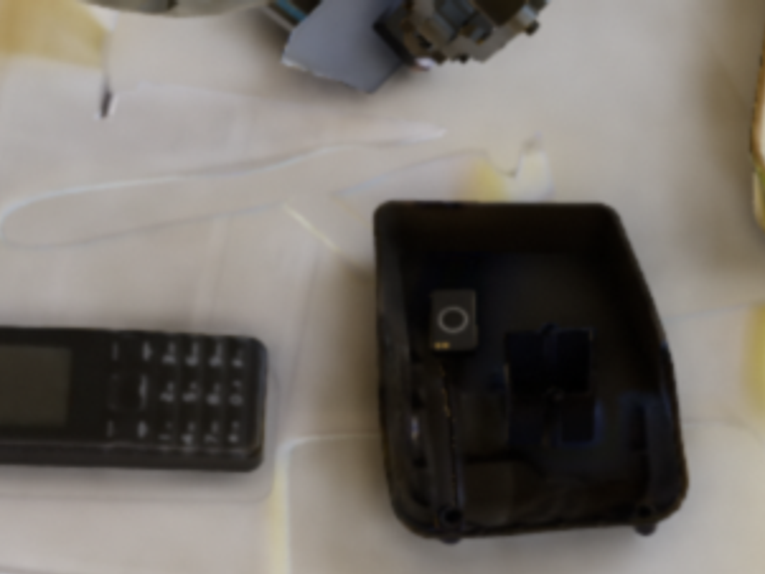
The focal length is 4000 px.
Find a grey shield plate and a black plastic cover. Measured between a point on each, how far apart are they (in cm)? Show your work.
Grey shield plate: at (336, 54), depth: about 142.4 cm
Black plastic cover: at (601, 415), depth: about 136.4 cm
Gap across the image: about 16.2 cm
Depth gap = 142.4 - 136.4 = 6.0 cm
Total distance = sqrt(gap across the image^2 + depth gap^2) = sqrt(16.2^2 + 6.0^2) = 17.3 cm
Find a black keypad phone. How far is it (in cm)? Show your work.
Position in the image: (209, 387)
Edges: (96, 467), (100, 328)
Apparent size = sqrt((100 - 96)^2 + (467 - 328)^2) = 139 px
Actual size: about 5.0 cm
Depth = focal length * actual size / apparent size = 4000 * 5.0 / 139 = 143.9 cm
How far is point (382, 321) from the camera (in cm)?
135.5
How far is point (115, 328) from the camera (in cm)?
136.1
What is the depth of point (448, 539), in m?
1.319
